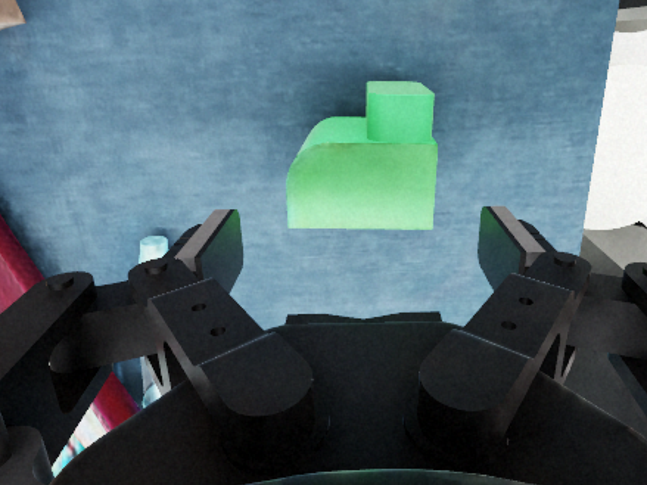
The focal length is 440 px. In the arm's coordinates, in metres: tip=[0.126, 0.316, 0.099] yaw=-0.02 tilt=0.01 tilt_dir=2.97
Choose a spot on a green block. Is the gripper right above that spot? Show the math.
Green block: pixel (364, 183)
Where the gripper would land: (361, 198)
Error right in the picture ≈ 0.001 m
Error up in the picture ≈ 0.007 m
Picture right, in the arm's axes = (cos(yaw), sin(yaw)) = (cos(-0.02), sin(-0.02)) = (1.000, -0.020)
Picture up, in the arm's axes = (-sin(yaw), cos(yaw)) = (0.020, 1.000)
Move = error right × picture right + error up × picture up = 0.001 × (1.000, -0.020) + 0.007 × (0.020, 1.000) = (0.001, 0.007) m
Goal = tip + move = (0.126, 0.316) + (0.001, 0.007) = (0.127, 0.323) m
Distance to move = √(0.001² + 0.007²) = 0.007 m
Lined up (within 0.02 m)? 0.007 < 0.02, so yes
